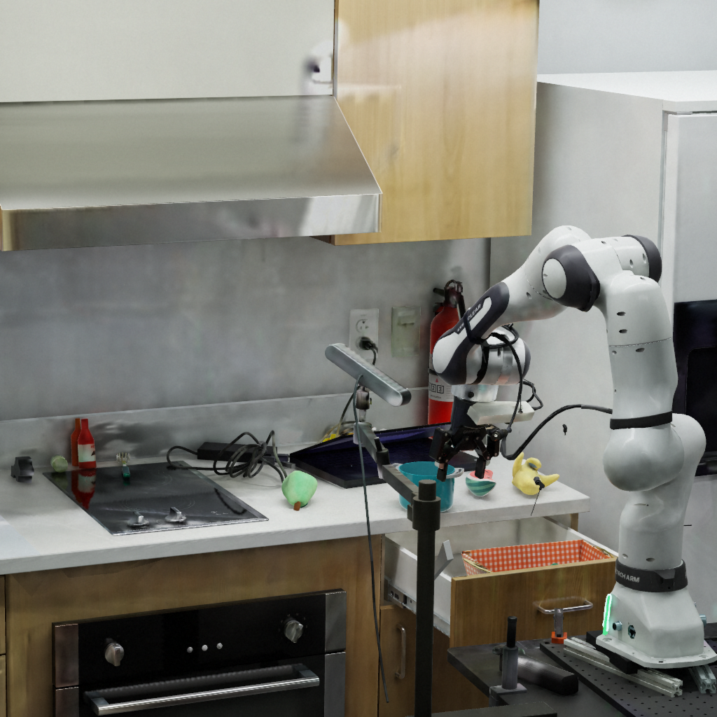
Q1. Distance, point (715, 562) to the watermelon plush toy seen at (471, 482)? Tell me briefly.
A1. Straight-line distance, point (715, 562) to the watermelon plush toy seen at (471, 482): 0.5 m.

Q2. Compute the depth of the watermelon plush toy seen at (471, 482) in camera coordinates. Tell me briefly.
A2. In camera coordinates, the watermelon plush toy seen at (471, 482) has a depth of 4.7 m.

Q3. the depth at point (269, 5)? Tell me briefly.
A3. In camera coordinates, point (269, 5) has a depth of 4.5 m.

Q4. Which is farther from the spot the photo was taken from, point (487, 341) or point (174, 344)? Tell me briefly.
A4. Checking point (487, 341) against point (174, 344), the farther from the camera turns out to be point (174, 344).

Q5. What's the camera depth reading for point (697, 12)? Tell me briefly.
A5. Seen from the camera, point (697, 12) lies at a depth of 5.3 m.

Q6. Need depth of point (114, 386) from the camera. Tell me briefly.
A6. Looking through the camera, point (114, 386) is about 4.9 m away.

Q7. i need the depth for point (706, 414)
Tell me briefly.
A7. In this image, the depth of point (706, 414) is roughly 4.6 m.

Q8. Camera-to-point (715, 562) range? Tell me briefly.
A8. From where the picture was taken, point (715, 562) is about 4.6 m away.

